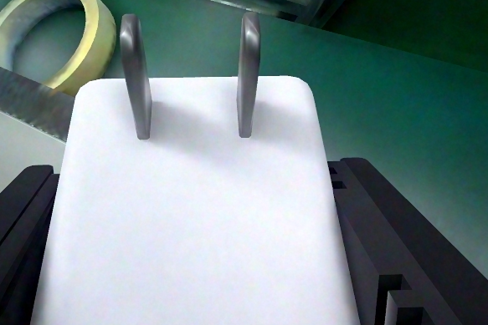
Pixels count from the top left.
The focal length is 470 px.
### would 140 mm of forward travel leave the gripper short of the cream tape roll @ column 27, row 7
yes

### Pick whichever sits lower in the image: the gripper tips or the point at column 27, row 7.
The gripper tips are lower in the image.

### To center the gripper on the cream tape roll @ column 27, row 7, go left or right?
Confirmed: left.

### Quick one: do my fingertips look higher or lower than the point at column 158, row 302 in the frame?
The fingertips are higher in the frame.

